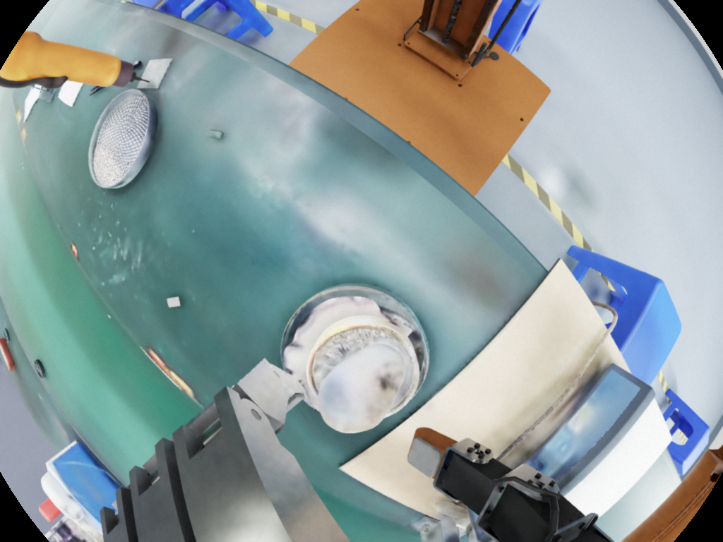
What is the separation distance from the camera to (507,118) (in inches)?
22.69

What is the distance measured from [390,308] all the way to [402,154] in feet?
0.399

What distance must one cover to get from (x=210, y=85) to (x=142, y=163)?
105 millimetres

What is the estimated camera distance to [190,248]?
22.9 cm

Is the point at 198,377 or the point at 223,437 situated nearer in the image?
the point at 223,437

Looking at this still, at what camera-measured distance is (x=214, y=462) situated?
0.060m

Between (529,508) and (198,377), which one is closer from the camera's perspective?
(529,508)

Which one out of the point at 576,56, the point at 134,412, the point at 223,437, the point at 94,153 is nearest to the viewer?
the point at 223,437

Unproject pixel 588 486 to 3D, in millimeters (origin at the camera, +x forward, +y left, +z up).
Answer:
(163, -231, -220)

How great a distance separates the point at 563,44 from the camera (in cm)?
78.4

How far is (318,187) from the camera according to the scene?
216mm

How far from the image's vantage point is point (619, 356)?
0.215 metres

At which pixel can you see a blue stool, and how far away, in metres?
(259, 25), 0.788 metres

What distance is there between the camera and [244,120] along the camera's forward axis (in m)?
0.212

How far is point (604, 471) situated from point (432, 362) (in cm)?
23.2

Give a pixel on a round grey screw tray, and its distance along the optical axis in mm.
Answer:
(131, 127), 210 mm

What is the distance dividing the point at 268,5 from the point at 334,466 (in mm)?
1576

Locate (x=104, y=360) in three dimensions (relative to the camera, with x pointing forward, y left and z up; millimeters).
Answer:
(258, 343, -120)

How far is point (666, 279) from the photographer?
0.887 m

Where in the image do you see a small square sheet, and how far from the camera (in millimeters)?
(159, 67), 204 millimeters
